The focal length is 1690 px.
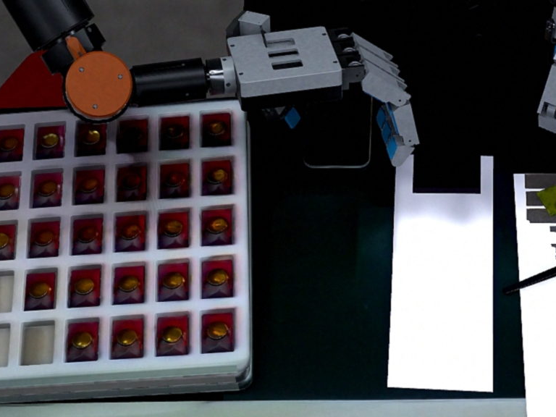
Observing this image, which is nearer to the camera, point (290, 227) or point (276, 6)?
point (290, 227)

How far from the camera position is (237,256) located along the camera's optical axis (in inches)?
74.24

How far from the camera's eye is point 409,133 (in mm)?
1916

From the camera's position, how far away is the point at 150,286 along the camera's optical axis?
73.77 inches

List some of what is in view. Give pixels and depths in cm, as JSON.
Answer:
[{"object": "white sheet", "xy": [460, 277], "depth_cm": 189.7}, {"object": "golden-amber round dome", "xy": [176, 337], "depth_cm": 183.4}]

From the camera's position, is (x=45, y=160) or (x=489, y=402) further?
(x=45, y=160)

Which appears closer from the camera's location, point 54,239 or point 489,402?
point 489,402

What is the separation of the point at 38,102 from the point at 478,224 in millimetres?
806

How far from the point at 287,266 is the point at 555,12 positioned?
1.366 ft

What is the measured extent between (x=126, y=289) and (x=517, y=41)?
0.944m

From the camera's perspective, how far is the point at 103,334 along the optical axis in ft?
6.050

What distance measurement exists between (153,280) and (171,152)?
176 mm

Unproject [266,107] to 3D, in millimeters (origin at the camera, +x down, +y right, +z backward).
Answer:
(-111, -13, -1857)

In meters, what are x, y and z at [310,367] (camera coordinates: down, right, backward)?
(0.174, 0.036, -1.852)

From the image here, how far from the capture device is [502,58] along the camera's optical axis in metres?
2.560

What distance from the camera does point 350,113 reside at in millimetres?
2029

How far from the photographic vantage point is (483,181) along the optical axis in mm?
1968

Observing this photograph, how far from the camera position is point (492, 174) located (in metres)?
1.972
